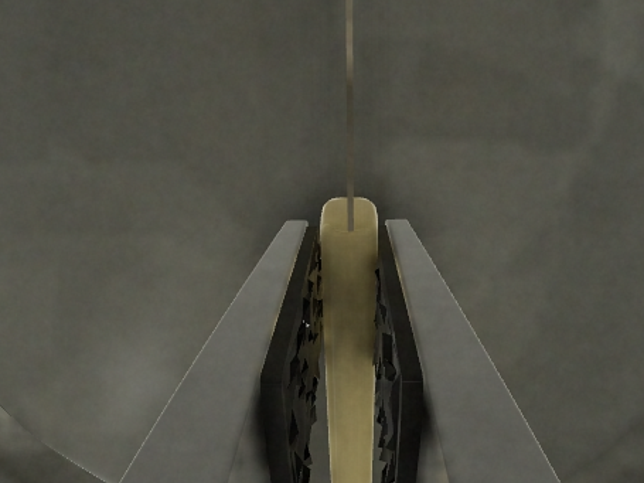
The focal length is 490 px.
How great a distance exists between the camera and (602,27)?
0.084 metres

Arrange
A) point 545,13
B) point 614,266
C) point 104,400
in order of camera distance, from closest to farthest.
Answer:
1. point 545,13
2. point 614,266
3. point 104,400

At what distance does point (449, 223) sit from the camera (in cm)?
10.5

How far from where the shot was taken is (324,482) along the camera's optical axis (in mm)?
146

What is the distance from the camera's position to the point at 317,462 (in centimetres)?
14.2

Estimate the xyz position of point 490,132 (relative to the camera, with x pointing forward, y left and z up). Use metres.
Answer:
(0.096, -0.035, 0.023)

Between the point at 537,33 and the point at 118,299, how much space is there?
116mm

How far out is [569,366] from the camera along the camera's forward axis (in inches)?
4.76

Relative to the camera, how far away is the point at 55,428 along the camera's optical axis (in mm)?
146

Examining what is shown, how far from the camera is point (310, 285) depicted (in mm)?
68

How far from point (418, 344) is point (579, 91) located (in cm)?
7.5

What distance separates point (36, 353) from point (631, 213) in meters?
0.169

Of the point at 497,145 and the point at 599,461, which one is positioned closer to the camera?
the point at 497,145

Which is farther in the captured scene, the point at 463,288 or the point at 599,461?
the point at 599,461

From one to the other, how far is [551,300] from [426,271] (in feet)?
0.213

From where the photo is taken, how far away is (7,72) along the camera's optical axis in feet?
0.311

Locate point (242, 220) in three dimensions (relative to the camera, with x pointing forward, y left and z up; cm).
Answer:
(10.8, 1.8, 0.5)
